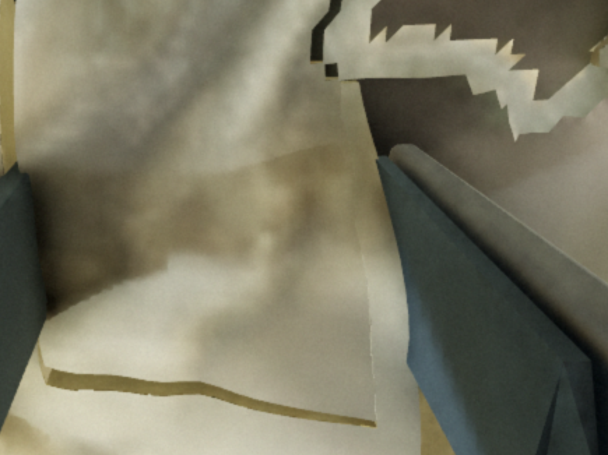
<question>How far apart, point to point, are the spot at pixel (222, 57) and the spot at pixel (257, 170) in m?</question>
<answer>about 0.015m</answer>
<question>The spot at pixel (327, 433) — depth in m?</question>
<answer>about 0.073m</answer>
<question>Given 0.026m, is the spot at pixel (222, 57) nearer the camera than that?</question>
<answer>no</answer>
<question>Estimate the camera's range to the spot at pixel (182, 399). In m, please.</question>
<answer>about 0.075m</answer>
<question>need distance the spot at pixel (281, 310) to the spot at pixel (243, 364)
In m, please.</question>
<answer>about 0.009m</answer>
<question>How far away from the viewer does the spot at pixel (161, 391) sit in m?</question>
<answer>about 0.075m</answer>
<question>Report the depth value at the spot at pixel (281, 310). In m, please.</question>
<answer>about 0.072m</answer>
